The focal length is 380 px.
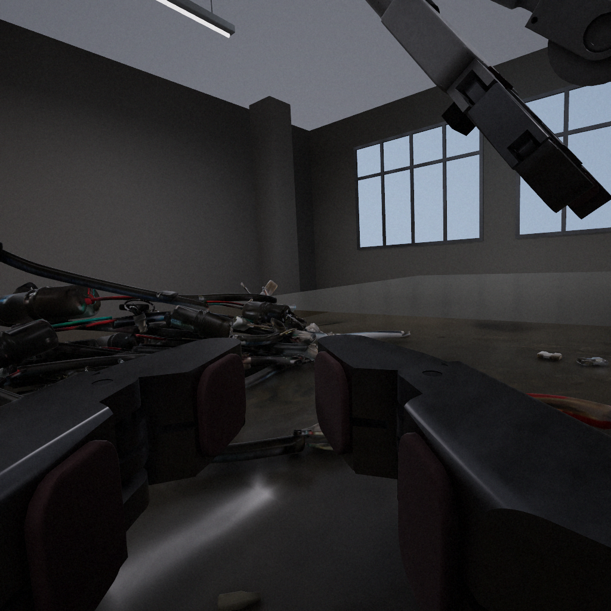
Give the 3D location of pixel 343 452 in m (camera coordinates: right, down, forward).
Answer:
(0.012, 0.046, 0.116)

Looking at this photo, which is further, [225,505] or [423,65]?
[423,65]

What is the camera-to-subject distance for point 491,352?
1.385ft

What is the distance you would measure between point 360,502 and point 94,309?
0.879ft

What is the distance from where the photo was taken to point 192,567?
13.9 centimetres

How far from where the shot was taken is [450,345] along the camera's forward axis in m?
0.466

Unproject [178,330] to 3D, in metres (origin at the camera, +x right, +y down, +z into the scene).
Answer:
(-0.122, 0.024, 0.361)

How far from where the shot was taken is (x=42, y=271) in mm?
271

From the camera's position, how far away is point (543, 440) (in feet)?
0.201

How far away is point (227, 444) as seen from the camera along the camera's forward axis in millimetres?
128

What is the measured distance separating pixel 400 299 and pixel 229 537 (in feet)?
3.041

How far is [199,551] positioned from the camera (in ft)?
0.481

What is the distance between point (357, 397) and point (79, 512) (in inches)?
2.79

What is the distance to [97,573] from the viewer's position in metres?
0.070

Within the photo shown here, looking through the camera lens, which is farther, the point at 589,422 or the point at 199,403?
the point at 589,422

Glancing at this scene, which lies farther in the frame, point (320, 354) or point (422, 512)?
point (320, 354)

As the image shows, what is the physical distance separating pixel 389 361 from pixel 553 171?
0.310 m
